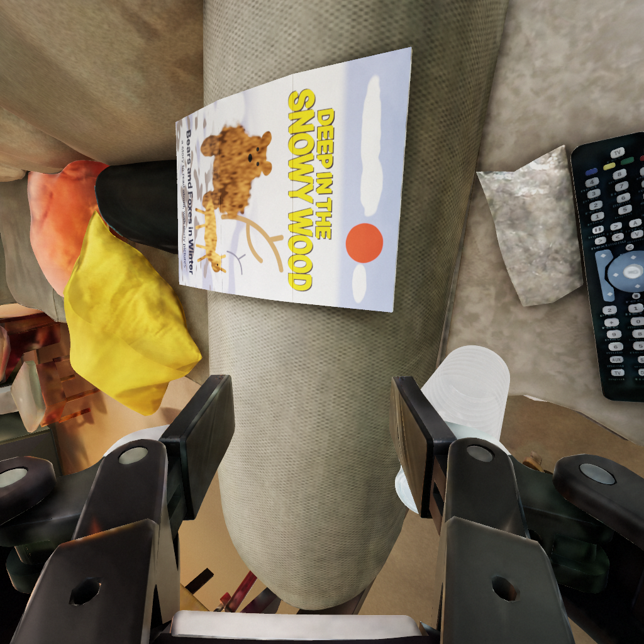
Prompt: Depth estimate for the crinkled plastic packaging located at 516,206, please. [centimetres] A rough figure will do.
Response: 26 cm

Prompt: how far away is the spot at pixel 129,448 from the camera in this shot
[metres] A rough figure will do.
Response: 0.06 m

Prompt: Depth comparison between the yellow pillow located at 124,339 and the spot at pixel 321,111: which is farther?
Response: The yellow pillow located at 124,339

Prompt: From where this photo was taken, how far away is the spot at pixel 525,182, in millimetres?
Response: 258 mm

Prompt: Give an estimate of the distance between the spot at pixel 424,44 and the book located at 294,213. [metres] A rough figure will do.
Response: 0.13 m

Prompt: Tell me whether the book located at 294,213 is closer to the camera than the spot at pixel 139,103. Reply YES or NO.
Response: YES

